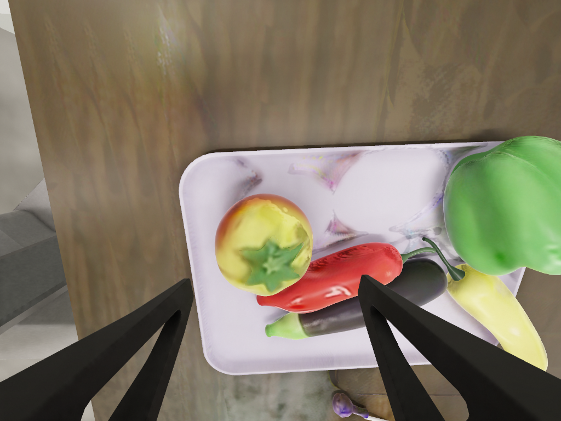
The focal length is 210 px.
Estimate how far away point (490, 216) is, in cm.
13.9
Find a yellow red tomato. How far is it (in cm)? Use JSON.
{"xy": [270, 225], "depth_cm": 12.6}
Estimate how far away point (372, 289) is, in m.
0.096
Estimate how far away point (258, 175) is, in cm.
17.3
